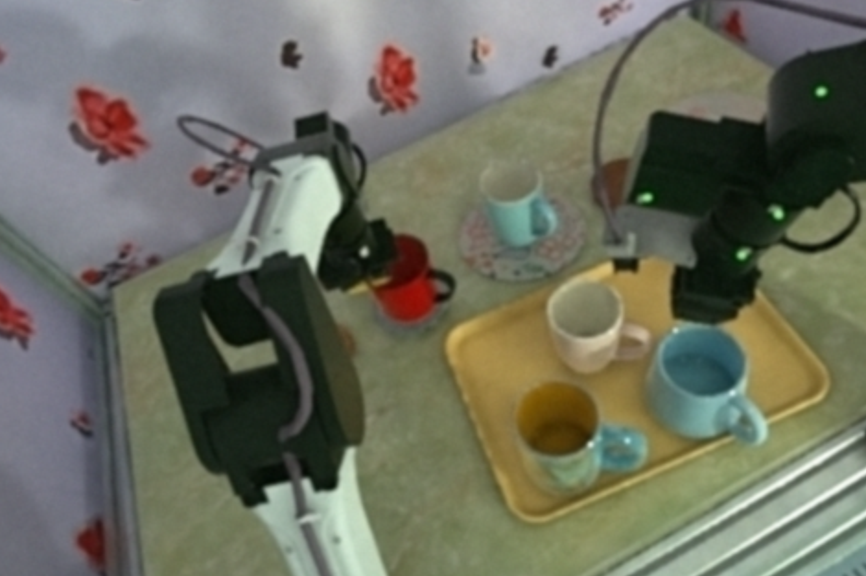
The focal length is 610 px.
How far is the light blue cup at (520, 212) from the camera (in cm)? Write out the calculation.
Physical size: about 12.1 cm
Edge pixels: (501, 160), (531, 242)
Size in the image = sqrt((531 - 501)^2 + (242 - 160)^2) = 87 px
Depth = focal length * physical size / size in the image = 610 * 12.1 / 87 = 84.8 cm
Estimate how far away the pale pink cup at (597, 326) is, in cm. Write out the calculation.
Physical size: about 9.9 cm
Edge pixels: (582, 278), (609, 360)
Size in the image = sqrt((609 - 582)^2 + (360 - 278)^2) = 86 px
Depth = focal length * physical size / size in the image = 610 * 9.9 / 86 = 70.2 cm
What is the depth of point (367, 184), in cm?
100.9
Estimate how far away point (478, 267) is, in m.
0.855
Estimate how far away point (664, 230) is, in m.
0.525
